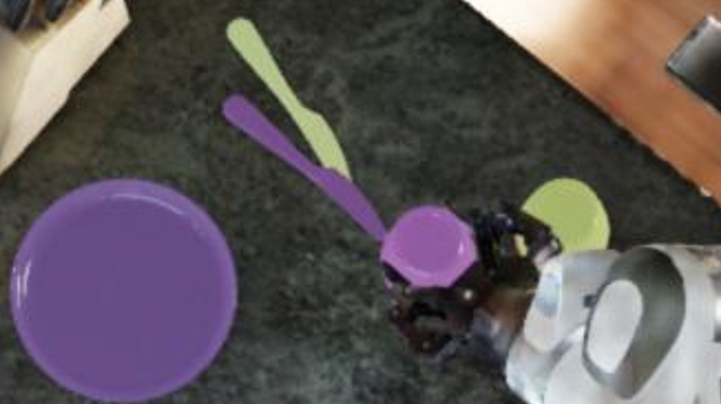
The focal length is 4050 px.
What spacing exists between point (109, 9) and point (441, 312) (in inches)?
15.18

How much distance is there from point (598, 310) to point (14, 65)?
0.535m

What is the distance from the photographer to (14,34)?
3.144 metres

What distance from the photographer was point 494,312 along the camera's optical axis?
304.9 centimetres

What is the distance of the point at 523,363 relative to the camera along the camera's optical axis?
9.877 ft

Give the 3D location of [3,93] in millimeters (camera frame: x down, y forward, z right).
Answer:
(-86, 3211, -284)

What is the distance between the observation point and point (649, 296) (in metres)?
2.900

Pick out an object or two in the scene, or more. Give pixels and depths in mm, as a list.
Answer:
- purple plate (80, 277): 3325 mm
- purple plastic knife (324, 177): 3332 mm

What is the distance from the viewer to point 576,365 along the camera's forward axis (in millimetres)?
2979

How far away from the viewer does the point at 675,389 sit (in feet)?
9.547

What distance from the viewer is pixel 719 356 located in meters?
2.923

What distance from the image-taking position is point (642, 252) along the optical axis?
9.597 feet

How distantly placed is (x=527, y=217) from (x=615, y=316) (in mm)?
216

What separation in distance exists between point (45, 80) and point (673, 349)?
612mm

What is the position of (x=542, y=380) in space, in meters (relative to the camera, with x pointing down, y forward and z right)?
(0.132, 2.994, 0.135)
